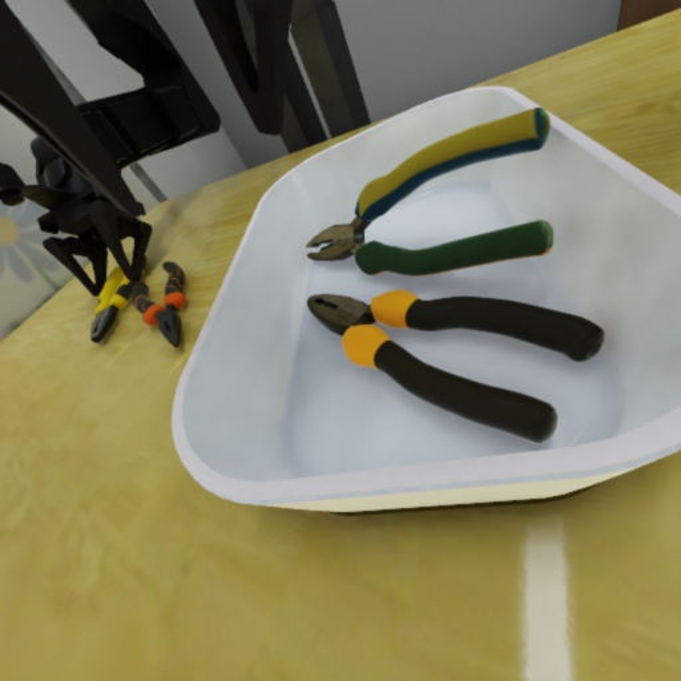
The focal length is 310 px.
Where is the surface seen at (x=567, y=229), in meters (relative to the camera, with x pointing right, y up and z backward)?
(0.094, 0.046, -0.129)

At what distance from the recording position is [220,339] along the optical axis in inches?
5.57

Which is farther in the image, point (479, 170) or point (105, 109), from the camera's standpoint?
point (105, 109)

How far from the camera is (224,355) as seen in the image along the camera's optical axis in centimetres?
14.0

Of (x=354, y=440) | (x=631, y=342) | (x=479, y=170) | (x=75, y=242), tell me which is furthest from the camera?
(x=75, y=242)

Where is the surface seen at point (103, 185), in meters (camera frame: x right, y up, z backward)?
(-0.071, 0.047, -0.094)

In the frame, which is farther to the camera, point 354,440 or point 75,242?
point 75,242

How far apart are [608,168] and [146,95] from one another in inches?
25.73

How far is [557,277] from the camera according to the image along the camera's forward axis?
14.0 centimetres

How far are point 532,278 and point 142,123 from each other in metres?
0.597

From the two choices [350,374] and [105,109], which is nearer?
[350,374]

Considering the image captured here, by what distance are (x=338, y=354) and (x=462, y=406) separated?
7.8cm

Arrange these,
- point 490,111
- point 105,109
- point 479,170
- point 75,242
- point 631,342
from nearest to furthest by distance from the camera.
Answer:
point 631,342 < point 490,111 < point 479,170 < point 75,242 < point 105,109

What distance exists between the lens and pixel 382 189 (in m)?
0.182

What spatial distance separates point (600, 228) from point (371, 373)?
0.105m

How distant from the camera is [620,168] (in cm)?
9.7

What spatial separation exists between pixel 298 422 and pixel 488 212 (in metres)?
0.176

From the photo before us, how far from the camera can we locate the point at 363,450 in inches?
5.23

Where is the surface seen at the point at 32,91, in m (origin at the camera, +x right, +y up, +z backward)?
(-0.068, 0.055, -0.069)

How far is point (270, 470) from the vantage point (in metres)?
0.123

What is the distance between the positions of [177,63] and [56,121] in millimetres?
691

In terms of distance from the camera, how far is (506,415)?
0.103 m

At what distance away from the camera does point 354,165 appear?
240 millimetres
